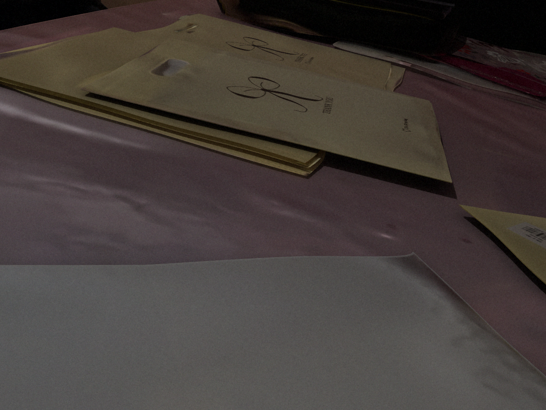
the cream bag at column 527, row 247 observed depth (centimetres)	45.0
relative depth pixel column 297, row 49 wrt pixel column 140, row 35 (centimetres)	14.2
pixel column 258, row 270 observed depth (centimetres)	35.6
pixel column 174, row 384 observed depth (centimetres)	27.0
pixel column 274, row 324 depth value (centimetres)	31.6
pixel column 189, row 347 observed depth (centimetres)	29.2
camera range to pixel column 339, row 4 (centimetres)	99.0
pixel column 174, row 384 to the cream bag at column 527, row 247 dist (centimetres)	28.6
